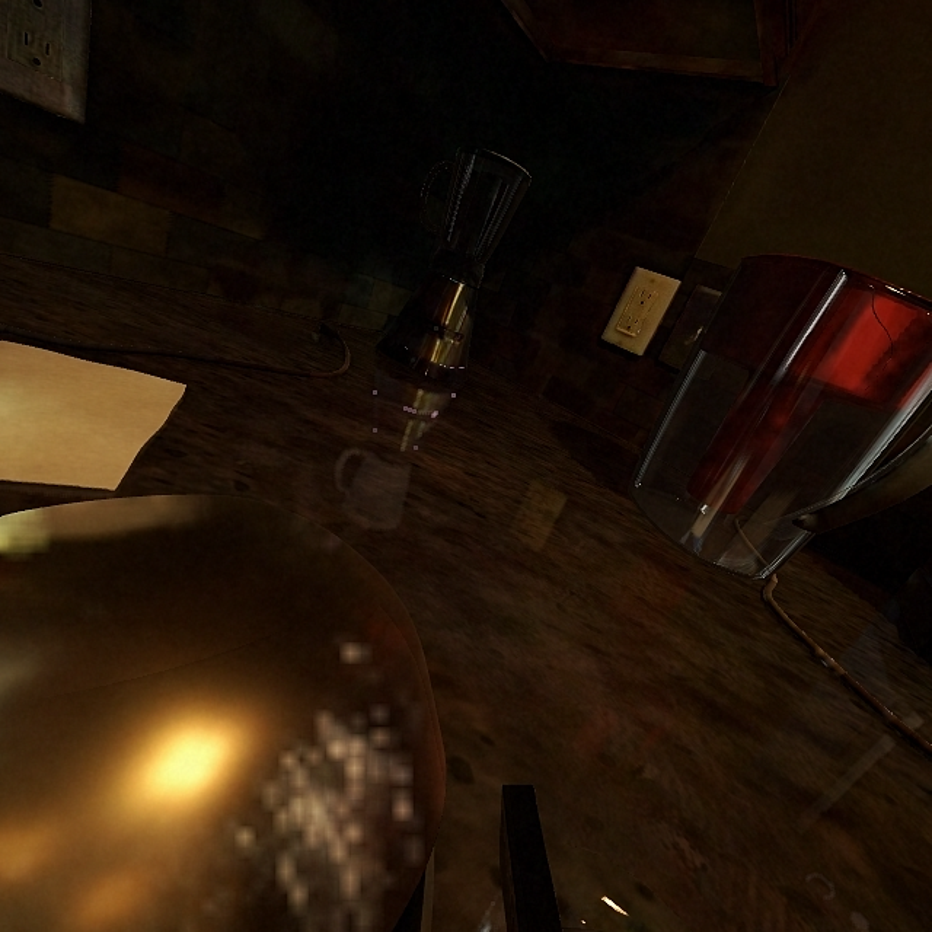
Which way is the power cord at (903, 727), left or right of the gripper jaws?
right

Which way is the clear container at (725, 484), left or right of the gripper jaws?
right

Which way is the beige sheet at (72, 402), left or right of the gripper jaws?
left

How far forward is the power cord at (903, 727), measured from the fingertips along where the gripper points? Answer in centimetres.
16.4 centimetres

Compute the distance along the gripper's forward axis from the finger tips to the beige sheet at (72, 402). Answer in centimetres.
17.2 centimetres

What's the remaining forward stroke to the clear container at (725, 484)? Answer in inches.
11.1 inches

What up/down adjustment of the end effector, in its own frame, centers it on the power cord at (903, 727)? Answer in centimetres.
10.1 centimetres down

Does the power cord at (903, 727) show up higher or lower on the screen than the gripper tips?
higher

